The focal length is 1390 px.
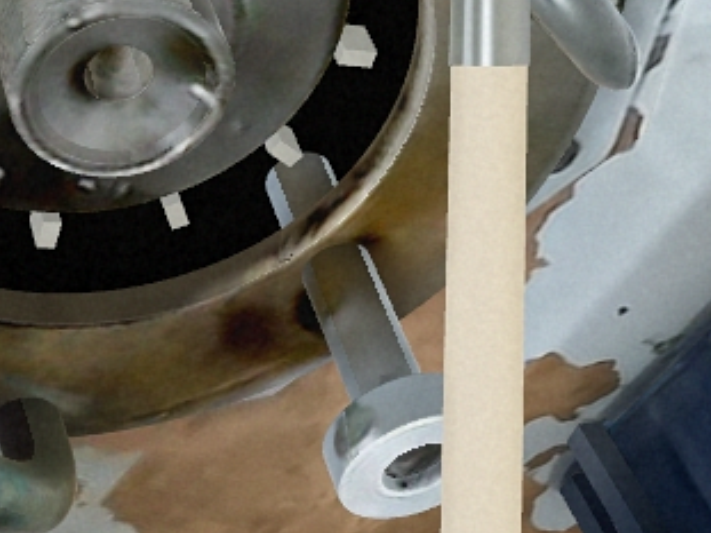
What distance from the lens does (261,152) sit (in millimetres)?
353

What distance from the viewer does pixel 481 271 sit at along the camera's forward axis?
0.284 ft

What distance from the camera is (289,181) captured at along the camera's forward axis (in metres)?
0.35

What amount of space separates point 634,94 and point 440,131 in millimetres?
88

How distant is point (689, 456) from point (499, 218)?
0.41 metres

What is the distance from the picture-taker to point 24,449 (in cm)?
32.8

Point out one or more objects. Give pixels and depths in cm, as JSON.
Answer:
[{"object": "pale wooden stick", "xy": [485, 467], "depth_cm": 8.8}]

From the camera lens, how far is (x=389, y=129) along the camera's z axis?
0.32m

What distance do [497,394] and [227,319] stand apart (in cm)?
25.8

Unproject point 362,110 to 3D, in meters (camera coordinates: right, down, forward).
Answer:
(0.002, -0.039, 0.354)

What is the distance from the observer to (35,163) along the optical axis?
1.062 feet

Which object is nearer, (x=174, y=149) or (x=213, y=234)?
(x=174, y=149)

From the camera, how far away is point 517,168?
0.283 feet

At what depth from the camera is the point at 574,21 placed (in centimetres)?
24.7

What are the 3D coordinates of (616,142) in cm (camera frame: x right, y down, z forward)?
(7.4, -3.5, 39.5)
